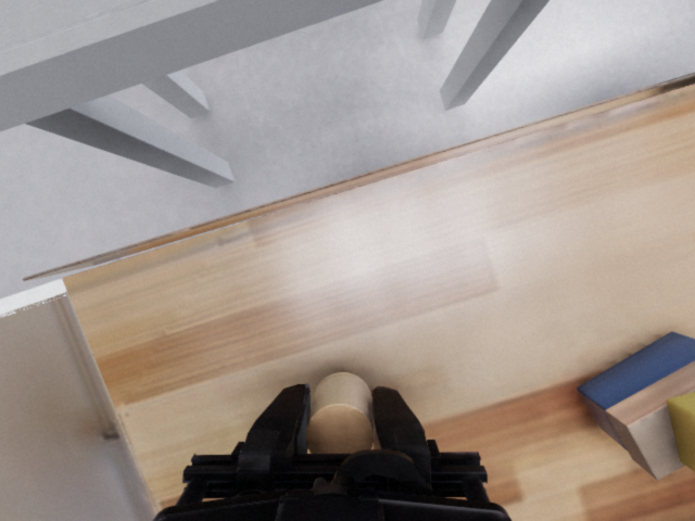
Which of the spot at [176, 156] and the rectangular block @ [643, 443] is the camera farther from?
the spot at [176, 156]
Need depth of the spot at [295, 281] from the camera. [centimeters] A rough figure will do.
Looks like 20 centimeters.
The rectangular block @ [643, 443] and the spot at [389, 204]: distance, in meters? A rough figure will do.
0.15 meters or so.
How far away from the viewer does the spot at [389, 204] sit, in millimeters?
191 millimeters from the camera.
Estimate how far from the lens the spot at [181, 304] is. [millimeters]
Close to 200 millimeters.
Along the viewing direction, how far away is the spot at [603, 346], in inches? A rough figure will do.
About 8 inches.
